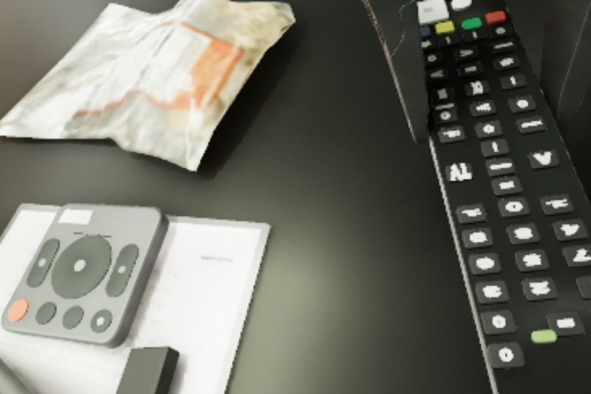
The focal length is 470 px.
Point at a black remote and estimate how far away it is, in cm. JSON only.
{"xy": [569, 338], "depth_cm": 12.3}
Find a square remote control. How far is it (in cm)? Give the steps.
Location: (91, 264)
Edge pixels: (59, 340), (110, 205)
Span in pixels = √((110 − 59)² + (340 − 205)²) = 144 px
Physical span ≈ 8.2 cm
Depth = focal length × physical span ÷ span in pixels = 470 × 8.2 ÷ 144 = 26.8 cm
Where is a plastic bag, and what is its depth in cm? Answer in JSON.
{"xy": [139, 68], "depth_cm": 32.3}
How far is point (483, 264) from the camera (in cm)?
13.8
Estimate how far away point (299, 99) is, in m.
0.324
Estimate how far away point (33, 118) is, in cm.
38.3
